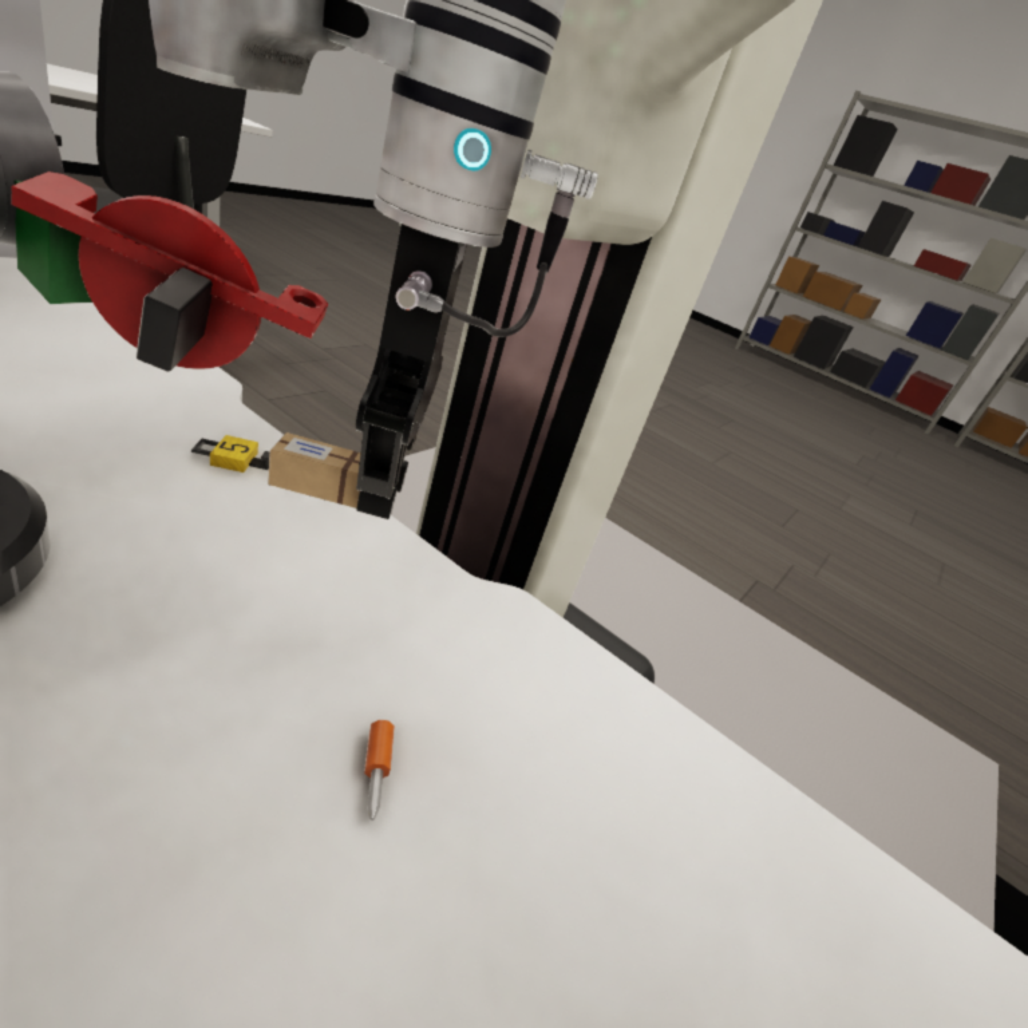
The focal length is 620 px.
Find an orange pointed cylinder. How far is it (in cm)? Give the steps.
Pixel: (378, 751)
Endpoints: (371, 820), (383, 720)
Size in the image = sqrt((383 - 371)^2 + (820 - 720)^2) = 101 px
Actual size ≈ 5.3 cm
Depth = focal length * actual size / size in the image = 620 * 5.3 / 101 = 32.5 cm
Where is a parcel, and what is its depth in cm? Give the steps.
Pixel: (296, 474)
Endpoints: (309, 495), (323, 443)
Size in the image = sqrt((323 - 309)^2 + (495 - 443)^2) = 54 px
Actual size ≈ 3.0 cm
Depth = focal length * actual size / size in the image = 620 * 3.0 / 54 = 34.4 cm
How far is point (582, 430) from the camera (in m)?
0.708
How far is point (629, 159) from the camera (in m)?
0.466
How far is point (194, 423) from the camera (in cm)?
56.9
